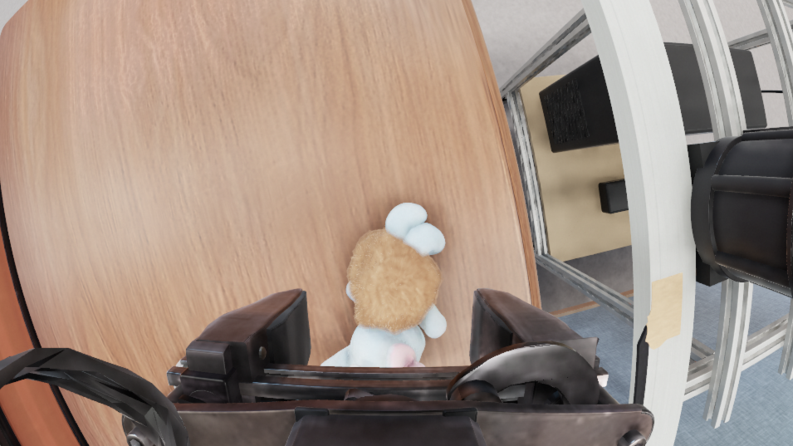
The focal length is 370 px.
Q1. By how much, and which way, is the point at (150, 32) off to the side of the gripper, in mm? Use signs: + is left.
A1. +151

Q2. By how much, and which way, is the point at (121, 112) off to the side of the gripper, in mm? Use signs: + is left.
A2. +169

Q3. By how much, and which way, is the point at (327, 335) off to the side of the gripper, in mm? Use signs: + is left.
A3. +34

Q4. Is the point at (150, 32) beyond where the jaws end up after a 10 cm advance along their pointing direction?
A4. no

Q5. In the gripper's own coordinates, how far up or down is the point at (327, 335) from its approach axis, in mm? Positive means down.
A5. +34

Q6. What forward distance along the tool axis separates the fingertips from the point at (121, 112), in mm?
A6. 78

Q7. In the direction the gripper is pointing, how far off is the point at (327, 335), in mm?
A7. 76

